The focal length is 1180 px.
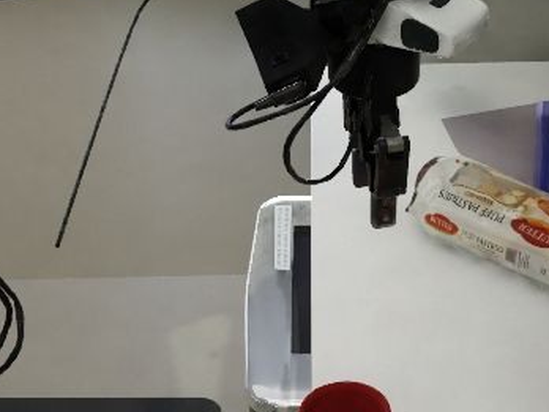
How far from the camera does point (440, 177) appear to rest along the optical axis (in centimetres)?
149.0

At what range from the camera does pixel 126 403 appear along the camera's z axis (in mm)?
1257

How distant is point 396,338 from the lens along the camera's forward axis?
1.358 meters

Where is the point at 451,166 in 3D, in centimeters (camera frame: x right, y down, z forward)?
(22.7, -5.1, 149.8)

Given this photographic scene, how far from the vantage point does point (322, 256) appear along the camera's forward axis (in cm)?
149.2

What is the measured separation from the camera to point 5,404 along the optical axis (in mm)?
1266

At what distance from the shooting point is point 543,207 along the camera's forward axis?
1.438m

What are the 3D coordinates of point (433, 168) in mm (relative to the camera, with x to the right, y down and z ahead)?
(203, -49, 1503)

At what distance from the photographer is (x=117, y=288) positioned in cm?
289.6

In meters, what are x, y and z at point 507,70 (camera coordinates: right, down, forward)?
(0.370, -0.217, 1.864)

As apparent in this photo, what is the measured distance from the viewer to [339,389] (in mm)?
1189

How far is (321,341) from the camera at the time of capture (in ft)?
4.462
